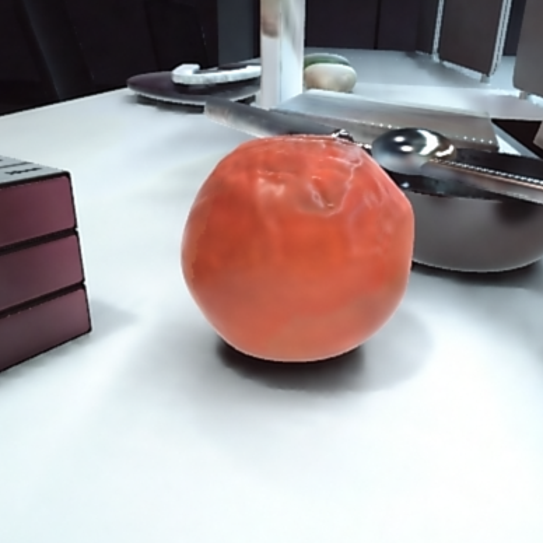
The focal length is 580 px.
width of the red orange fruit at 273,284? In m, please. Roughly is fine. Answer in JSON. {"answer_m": 0.07}
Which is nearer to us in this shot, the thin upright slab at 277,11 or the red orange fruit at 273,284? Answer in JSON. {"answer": "red orange fruit"}
